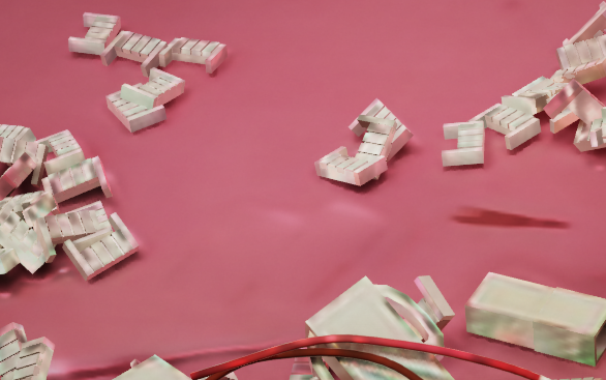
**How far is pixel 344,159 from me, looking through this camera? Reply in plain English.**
Estimated at 18.1 inches.

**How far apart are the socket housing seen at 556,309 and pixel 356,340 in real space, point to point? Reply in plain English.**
Just about 1.6 inches.

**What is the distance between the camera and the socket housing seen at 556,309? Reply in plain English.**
Roughly 16.4 inches.

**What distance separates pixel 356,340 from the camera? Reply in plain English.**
Roughly 15.5 inches.

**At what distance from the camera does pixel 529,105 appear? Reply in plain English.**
It's about 18.4 inches away.

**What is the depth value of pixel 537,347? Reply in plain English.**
It's roughly 16.4 inches from the lens.

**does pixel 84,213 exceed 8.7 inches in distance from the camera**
yes

